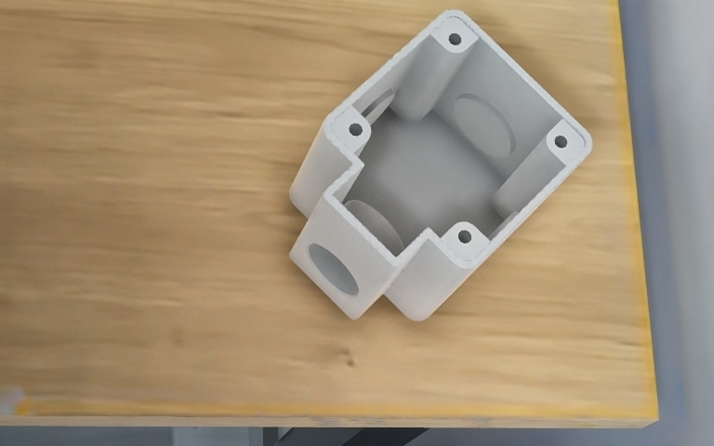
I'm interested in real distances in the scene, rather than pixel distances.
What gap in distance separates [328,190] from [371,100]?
0.043 meters

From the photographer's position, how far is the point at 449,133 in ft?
1.536

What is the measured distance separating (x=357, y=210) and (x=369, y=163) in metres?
0.036

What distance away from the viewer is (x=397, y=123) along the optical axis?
0.465 m

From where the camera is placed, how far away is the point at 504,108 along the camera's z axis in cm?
43.9

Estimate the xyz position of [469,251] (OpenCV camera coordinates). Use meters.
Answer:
(0.030, 0.007, 0.402)

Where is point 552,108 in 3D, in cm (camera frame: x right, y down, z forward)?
(5.4, -3.1, 42.1)

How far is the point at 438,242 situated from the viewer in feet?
1.312

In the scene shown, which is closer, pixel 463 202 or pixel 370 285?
pixel 370 285

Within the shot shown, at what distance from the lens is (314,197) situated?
436 mm

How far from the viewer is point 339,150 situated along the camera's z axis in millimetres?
403

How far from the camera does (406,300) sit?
17.29 inches

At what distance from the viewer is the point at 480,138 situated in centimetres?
45.8

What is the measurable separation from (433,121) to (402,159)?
0.017m

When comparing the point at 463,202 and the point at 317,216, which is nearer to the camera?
the point at 317,216
